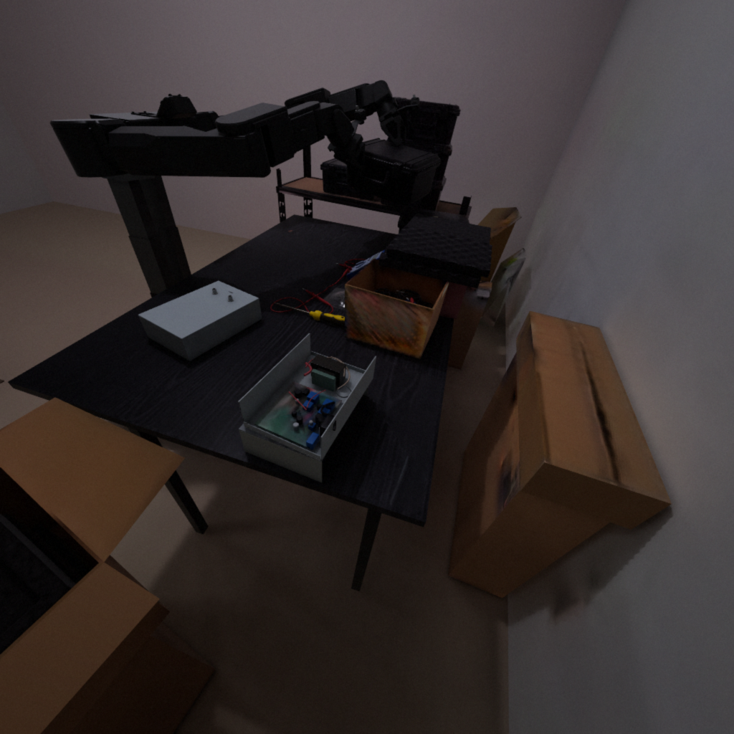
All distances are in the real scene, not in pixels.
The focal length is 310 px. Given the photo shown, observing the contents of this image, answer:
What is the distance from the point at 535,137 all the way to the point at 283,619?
3002 millimetres

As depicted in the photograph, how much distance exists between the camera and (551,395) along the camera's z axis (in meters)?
0.711

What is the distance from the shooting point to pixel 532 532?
771mm

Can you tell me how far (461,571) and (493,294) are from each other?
164.9 centimetres

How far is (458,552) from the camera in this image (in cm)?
104.4

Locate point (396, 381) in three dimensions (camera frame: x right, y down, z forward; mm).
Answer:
(64, 32, 680)

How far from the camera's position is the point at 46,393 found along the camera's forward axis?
57.0cm

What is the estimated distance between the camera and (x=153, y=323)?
2.150ft

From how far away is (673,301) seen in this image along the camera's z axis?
2.266 ft

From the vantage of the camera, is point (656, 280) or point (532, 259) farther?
point (532, 259)

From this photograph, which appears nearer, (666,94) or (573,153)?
(666,94)

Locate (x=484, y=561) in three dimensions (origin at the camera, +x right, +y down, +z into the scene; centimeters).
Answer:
(35.3, 58.2, 94.1)

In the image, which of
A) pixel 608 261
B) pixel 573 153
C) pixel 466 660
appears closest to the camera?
pixel 466 660

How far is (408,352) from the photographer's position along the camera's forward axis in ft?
2.441

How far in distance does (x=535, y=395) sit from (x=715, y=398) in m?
0.277

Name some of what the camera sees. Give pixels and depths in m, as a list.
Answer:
- black foam sheet (469,249): 0.821 m
- black hard carrying case (393,179): 1.007 m

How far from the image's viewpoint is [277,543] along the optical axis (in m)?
1.114

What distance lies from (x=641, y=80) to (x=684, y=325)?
122.5 cm
